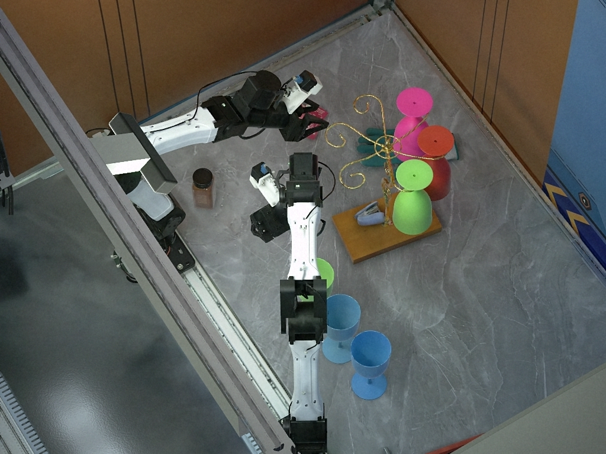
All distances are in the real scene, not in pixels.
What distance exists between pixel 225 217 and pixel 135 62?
1.282ft

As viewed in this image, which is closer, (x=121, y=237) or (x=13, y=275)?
(x=121, y=237)

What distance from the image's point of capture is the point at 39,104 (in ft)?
11.028

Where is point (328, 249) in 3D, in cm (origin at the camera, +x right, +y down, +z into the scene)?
(5.5, 5.0, 433.3)

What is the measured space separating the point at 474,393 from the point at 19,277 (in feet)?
3.315

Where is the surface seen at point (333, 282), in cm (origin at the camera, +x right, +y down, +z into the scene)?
(6.6, 11.9, 429.3)

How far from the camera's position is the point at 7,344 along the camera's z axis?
422.3 centimetres

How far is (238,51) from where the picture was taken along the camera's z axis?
4.539 meters

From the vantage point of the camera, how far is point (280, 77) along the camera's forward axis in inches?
179.51

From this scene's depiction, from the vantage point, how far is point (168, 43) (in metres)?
4.356

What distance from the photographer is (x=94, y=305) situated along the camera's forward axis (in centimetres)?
427.2

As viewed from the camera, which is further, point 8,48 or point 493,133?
point 493,133

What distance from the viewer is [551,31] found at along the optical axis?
157.73 inches

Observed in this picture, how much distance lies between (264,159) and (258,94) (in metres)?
0.412

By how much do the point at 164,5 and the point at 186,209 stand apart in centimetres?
46.1

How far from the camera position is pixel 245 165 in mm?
4442

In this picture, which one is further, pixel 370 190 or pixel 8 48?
pixel 370 190
